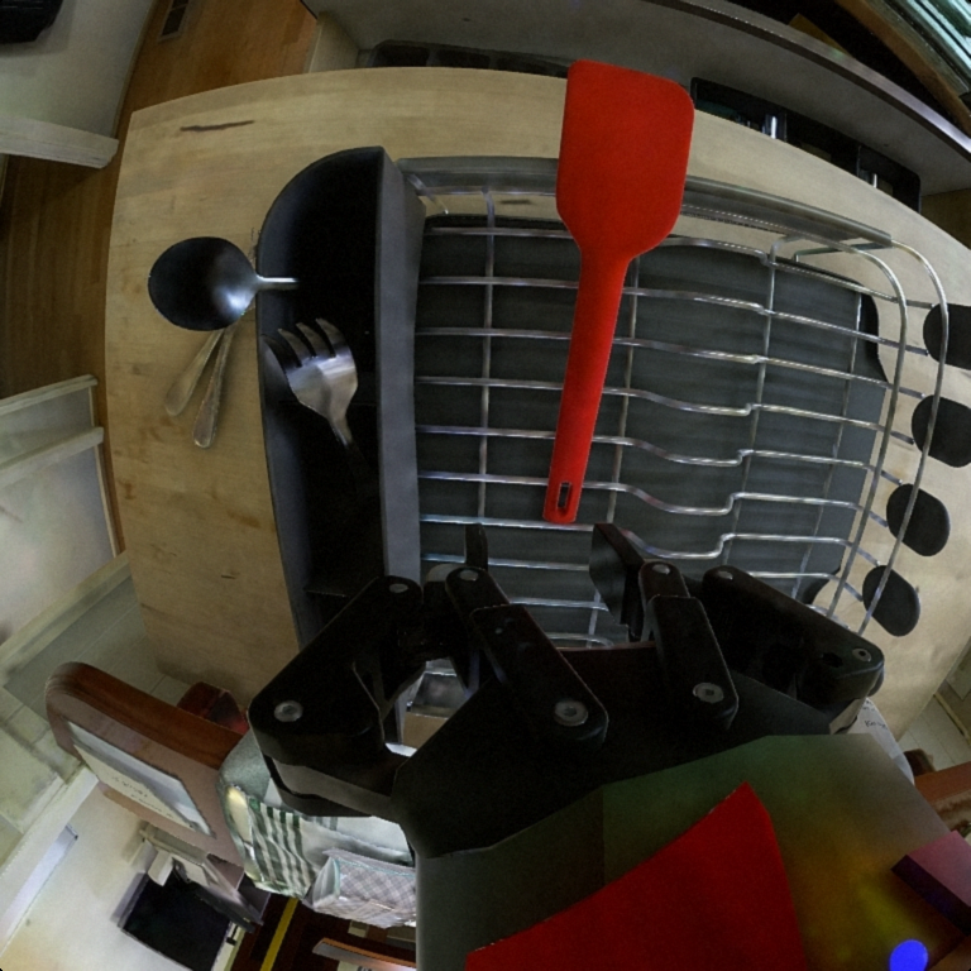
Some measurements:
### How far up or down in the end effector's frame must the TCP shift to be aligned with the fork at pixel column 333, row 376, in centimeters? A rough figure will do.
up: 6 centimeters

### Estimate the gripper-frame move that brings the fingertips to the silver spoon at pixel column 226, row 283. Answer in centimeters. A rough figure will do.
left: 12 centimeters; up: 10 centimeters; forward: 2 centimeters

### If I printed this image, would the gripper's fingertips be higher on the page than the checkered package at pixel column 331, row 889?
yes

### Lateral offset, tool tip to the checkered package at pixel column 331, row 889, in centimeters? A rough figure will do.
left: 14 centimeters

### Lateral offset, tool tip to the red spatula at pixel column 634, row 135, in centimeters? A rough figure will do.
right: 4 centimeters

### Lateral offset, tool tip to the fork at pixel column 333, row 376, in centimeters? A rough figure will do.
left: 8 centimeters

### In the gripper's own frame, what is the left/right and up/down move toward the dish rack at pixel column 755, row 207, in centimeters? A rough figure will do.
right: 12 centimeters; up: 15 centimeters

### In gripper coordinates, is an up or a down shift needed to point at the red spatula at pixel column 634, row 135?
up

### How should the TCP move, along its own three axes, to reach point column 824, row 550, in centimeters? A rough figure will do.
right: 28 centimeters; down: 8 centimeters; forward: 12 centimeters

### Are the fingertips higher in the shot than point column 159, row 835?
yes

